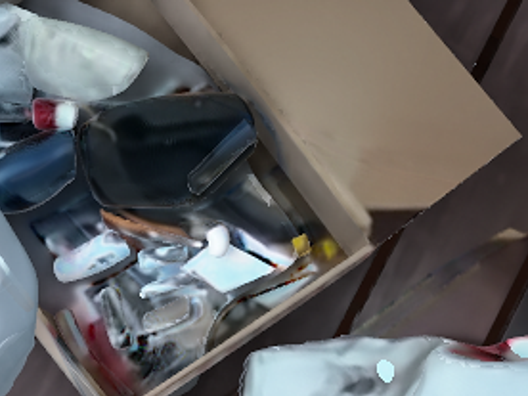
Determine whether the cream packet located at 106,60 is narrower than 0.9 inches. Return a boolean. False
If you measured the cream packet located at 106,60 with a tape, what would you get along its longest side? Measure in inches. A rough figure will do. About 2 inches.
